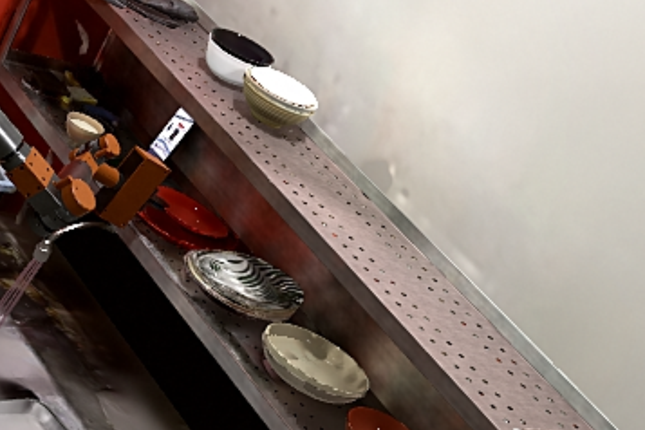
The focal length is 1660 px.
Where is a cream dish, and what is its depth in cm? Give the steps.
Location: (304, 360)
Edges: (265, 331), (367, 390)
Span in pixels = sqrt((367 - 265)^2 + (390 - 331)^2) = 118 px
True span: about 23.2 cm
Depth = focal length * true span / span in pixels = 1660 * 23.2 / 118 = 326.4 cm
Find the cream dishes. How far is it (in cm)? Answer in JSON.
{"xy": [275, 362], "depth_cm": 318.7}
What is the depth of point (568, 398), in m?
2.95
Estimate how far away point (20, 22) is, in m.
3.91
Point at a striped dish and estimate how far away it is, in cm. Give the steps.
Location: (228, 271)
Edges: (193, 253), (277, 295)
Span in pixels = sqrt((277 - 193)^2 + (295 - 253)^2) = 94 px
True span: about 19.5 cm
Depth = focal length * true span / span in pixels = 1660 * 19.5 / 94 = 344.4 cm
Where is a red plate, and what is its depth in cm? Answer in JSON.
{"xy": [194, 215], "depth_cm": 361.1}
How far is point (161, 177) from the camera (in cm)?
340.5
